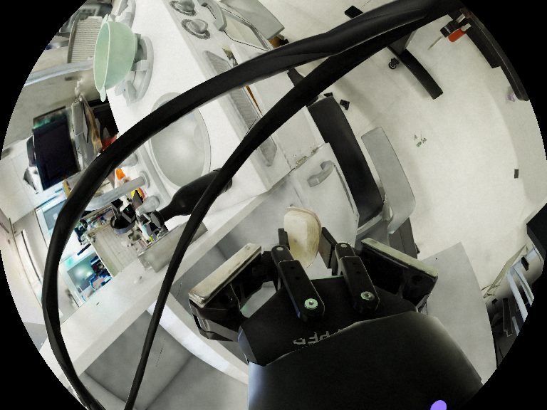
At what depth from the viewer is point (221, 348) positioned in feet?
0.426

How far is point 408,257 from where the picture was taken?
9.5 cm

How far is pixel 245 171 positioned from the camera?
217 millimetres

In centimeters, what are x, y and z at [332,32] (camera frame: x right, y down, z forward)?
(1.1, -3.2, 2.4)

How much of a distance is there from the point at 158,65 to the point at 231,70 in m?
0.302

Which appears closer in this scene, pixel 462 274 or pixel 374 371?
pixel 374 371

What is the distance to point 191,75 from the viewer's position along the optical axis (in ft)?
0.607

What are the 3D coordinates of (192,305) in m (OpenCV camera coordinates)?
(-0.036, 0.044, 0.071)

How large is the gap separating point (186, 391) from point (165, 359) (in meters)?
0.088

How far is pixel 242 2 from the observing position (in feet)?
0.925

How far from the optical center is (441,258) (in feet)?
0.701

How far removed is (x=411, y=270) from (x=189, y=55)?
0.305 m

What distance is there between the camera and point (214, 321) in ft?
0.236

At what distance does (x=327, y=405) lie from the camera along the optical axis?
0.021m

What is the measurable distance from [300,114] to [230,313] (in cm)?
40.3

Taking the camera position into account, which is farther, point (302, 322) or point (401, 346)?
point (302, 322)

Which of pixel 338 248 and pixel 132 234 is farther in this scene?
pixel 132 234
